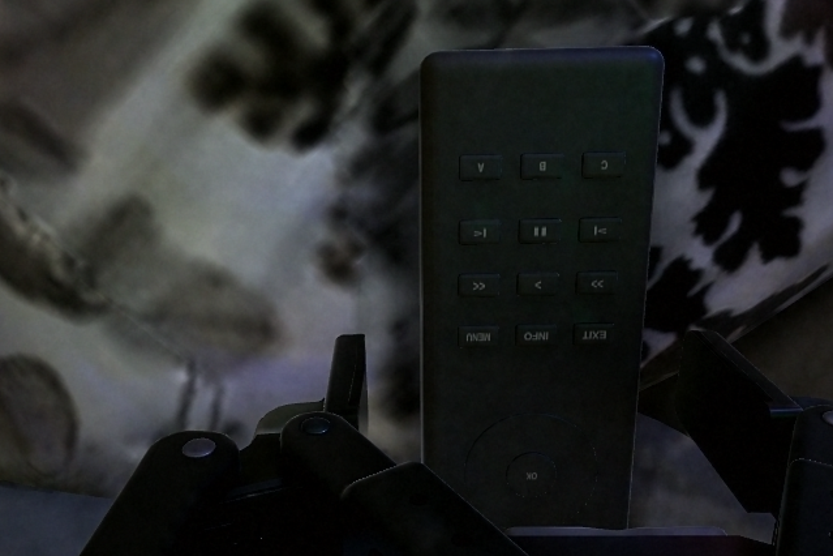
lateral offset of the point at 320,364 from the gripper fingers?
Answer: Left 1.9 in.
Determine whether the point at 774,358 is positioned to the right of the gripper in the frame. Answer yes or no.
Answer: Yes.
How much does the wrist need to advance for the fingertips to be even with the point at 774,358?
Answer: 1.1 in.
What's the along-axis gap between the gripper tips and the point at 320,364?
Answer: 0.6 in.
